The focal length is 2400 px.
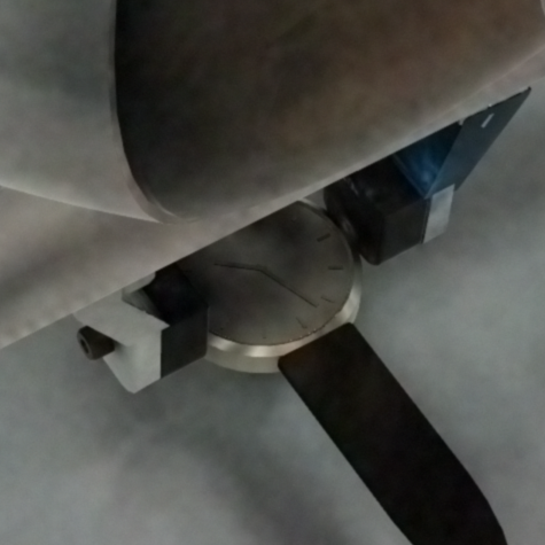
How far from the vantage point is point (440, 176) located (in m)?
0.395

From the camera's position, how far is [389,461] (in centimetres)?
38.7

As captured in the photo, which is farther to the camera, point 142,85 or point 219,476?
point 219,476

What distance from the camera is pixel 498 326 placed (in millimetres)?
444

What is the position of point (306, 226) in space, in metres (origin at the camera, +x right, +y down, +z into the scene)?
(0.006, -0.008, 0.413)

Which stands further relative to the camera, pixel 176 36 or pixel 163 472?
pixel 163 472

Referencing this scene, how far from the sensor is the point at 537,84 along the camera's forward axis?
1.566ft

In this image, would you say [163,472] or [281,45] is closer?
[281,45]

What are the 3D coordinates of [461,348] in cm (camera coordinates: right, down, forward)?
(3.5, 1.4, 44.1)

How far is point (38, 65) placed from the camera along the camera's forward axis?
15.2 cm

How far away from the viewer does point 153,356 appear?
38.6 centimetres

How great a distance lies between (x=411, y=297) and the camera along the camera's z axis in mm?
447

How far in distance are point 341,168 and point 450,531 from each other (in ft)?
0.686

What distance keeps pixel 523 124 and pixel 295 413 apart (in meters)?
0.081

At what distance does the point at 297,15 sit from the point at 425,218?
255 millimetres

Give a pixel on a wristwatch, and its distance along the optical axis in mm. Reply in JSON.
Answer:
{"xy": [309, 280], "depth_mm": 407}

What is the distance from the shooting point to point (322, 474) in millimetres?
425
